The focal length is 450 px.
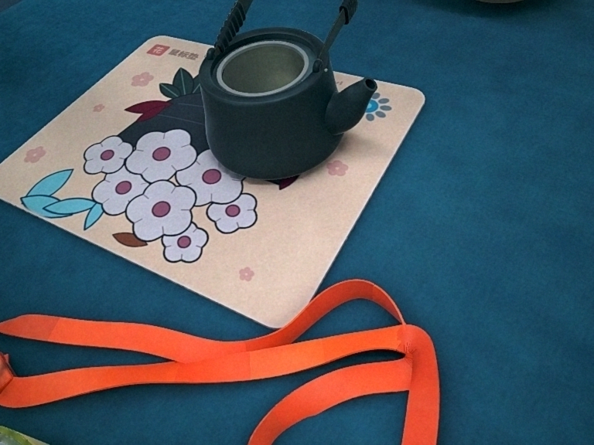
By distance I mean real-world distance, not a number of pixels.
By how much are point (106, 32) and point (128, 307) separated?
32.0cm

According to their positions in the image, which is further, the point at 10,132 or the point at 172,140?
the point at 10,132

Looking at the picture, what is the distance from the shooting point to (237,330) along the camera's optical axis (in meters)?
0.235

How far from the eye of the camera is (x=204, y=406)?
0.214 m

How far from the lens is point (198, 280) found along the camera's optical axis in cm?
25.4

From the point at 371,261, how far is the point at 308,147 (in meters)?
0.079

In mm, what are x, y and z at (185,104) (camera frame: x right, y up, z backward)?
(-88, 92, -355)

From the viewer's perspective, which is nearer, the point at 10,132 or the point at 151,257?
the point at 151,257

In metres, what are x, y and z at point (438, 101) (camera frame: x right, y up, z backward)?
(0.102, 0.087, -0.325)

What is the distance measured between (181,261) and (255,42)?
15.0 centimetres

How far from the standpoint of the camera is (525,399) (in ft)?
0.652

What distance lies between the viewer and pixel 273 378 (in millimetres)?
218

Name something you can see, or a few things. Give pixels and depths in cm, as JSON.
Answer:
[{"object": "orange lanyard", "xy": [423, 426], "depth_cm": 19.2}, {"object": "black kettle", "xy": [267, 144], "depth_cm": 26.8}]

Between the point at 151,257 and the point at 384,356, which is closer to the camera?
the point at 384,356

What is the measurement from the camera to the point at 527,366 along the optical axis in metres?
0.207

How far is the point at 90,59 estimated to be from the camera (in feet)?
1.378

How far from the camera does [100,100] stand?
1.221 ft

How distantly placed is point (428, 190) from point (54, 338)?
0.228 meters
